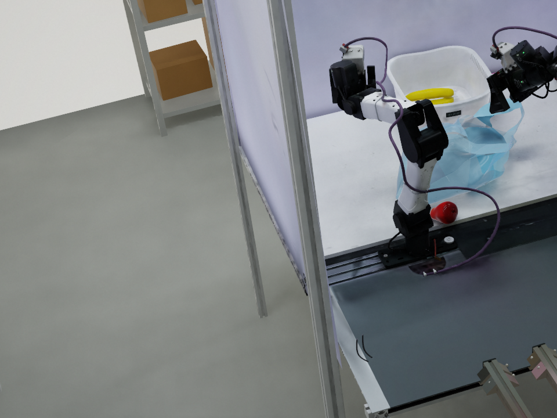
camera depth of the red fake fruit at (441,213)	2.74 metres
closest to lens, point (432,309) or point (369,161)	point (432,309)
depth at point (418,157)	2.40 metres
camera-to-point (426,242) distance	2.64 metres
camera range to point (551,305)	2.45 metres
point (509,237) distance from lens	2.68 metres
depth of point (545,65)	2.60 metres
